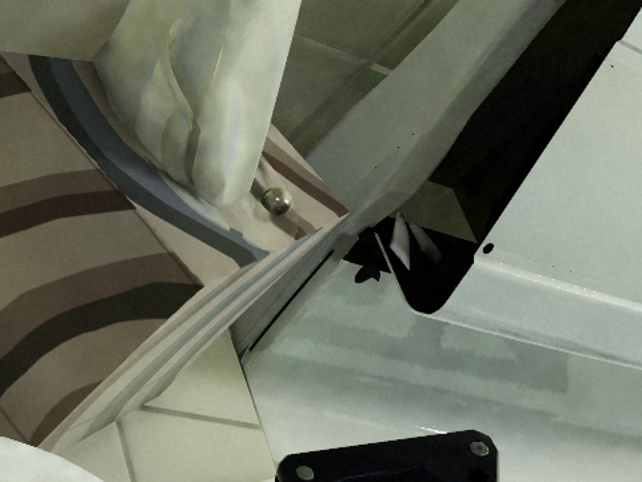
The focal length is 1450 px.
Which is further off, the surface at (62, 445) or the surface at (211, 279)? Return JSON. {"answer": "surface at (62, 445)"}
Depth to the surface at (361, 277), please. Measure in cm. Return JSON. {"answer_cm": 65.7}
Work out whether the surface at (445, 83) or the surface at (115, 92) is the more distant one. Return JSON. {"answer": "surface at (445, 83)"}
Measure the striped tissue box at (58, 249) to the surface at (445, 83), straight line. Measure in cm. Return JSON. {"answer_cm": 20.4}
Tell me the distance between the surface at (361, 277) and the surface at (115, 92). Measure in cm. Return JSON. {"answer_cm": 19.7}
Identify the one closer to the camera: the surface at (98, 350) or the surface at (599, 16). Return JSON. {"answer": "surface at (98, 350)"}
